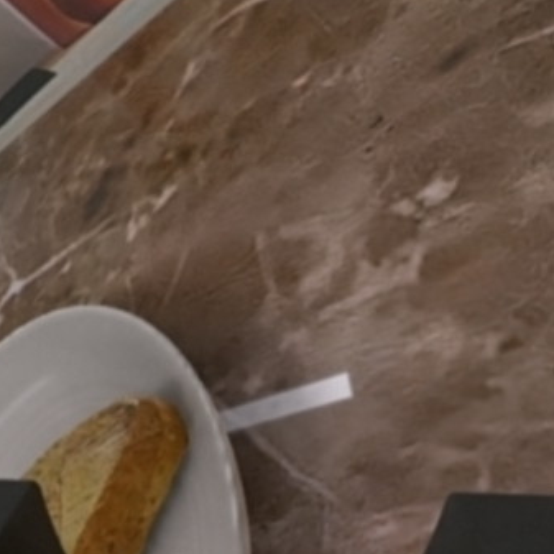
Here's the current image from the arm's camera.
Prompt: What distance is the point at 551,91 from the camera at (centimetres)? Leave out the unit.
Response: 21.1

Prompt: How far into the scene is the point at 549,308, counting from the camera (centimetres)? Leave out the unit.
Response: 17.7

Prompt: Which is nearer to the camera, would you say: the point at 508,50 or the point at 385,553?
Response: point at 385,553

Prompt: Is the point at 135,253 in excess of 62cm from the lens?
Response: No.

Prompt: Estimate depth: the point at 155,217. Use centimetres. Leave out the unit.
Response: 31.2

